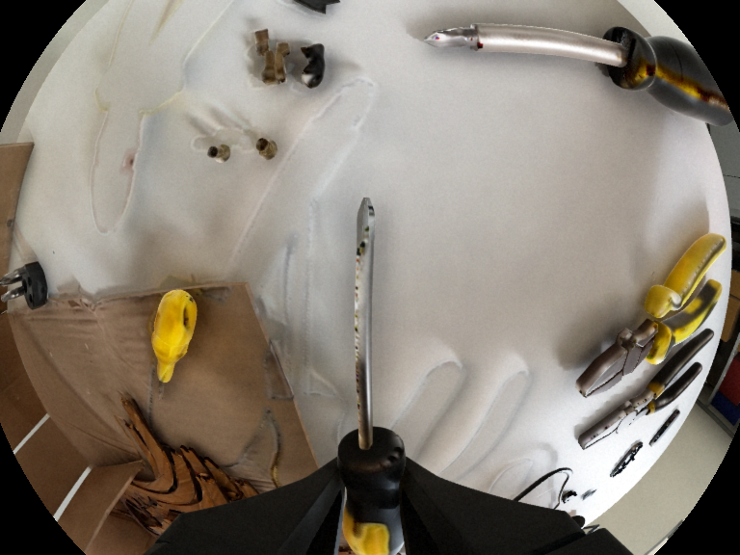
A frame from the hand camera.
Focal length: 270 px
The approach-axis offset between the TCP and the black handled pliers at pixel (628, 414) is 1.2 cm.
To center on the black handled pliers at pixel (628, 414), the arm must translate right.
